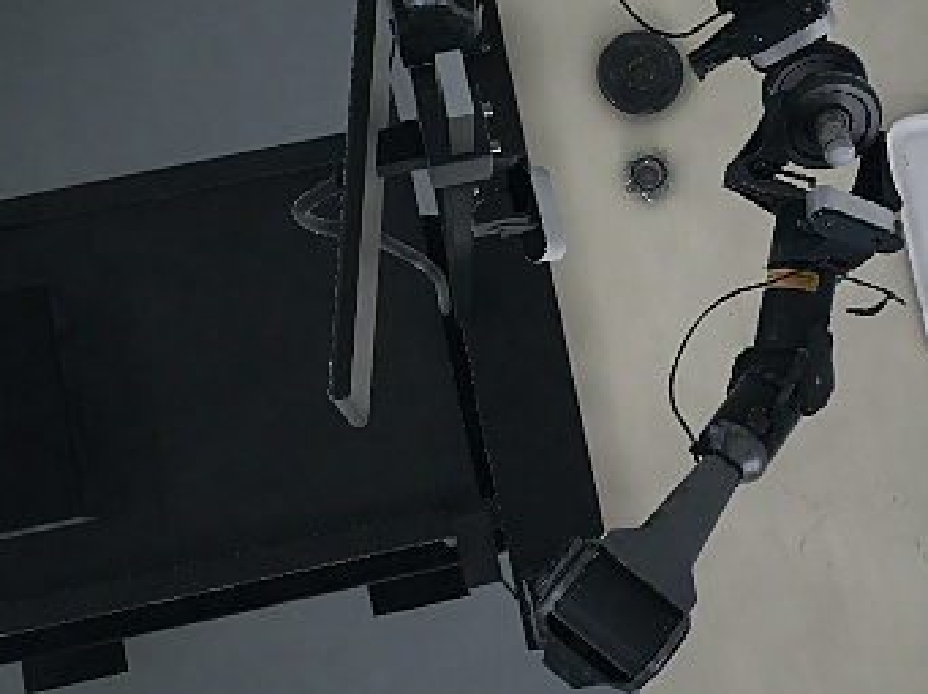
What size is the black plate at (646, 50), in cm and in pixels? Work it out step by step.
Physical size ≈ 9.1 cm
Edges: (609, 42), (670, 103)
Apparent size = √((670 - 609)² + (103 - 42)²) = 86 px
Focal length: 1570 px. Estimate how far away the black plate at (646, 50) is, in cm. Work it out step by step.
Distance from the camera = focal length · physical size / apparent size = 1570 · 9.1 / 86 = 166.1 cm
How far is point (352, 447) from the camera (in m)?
1.582
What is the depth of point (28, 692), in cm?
214.8
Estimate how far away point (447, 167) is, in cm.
95.4
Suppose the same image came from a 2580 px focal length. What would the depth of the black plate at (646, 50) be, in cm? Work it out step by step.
Distance from the camera = focal length · physical size / apparent size = 2580 · 9.1 / 86 = 273.0 cm
